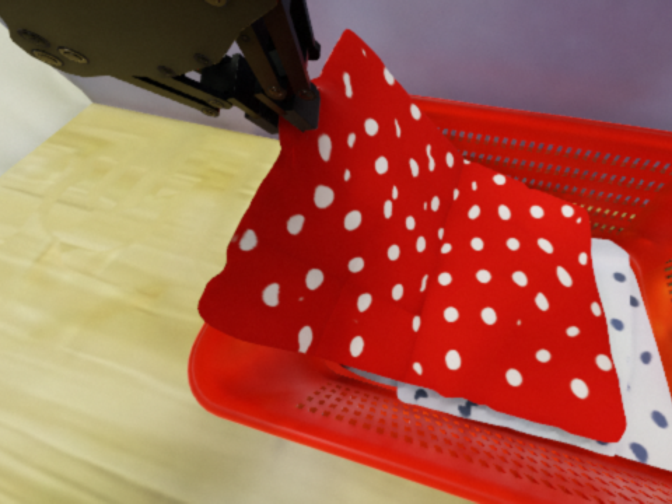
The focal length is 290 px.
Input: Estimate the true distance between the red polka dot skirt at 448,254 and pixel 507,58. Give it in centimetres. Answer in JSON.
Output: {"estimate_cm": 16.5}
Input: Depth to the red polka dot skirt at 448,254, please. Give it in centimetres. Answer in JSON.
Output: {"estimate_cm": 21.4}
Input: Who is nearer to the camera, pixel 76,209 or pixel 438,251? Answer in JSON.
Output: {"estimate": "pixel 438,251"}
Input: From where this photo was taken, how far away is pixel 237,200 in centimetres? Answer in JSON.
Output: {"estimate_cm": 35.3}
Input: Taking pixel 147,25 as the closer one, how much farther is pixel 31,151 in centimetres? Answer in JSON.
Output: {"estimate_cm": 36.6}
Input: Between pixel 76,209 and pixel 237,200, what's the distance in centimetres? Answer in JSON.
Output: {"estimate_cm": 18.6}
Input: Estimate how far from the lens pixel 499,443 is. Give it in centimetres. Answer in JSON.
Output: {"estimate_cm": 16.8}
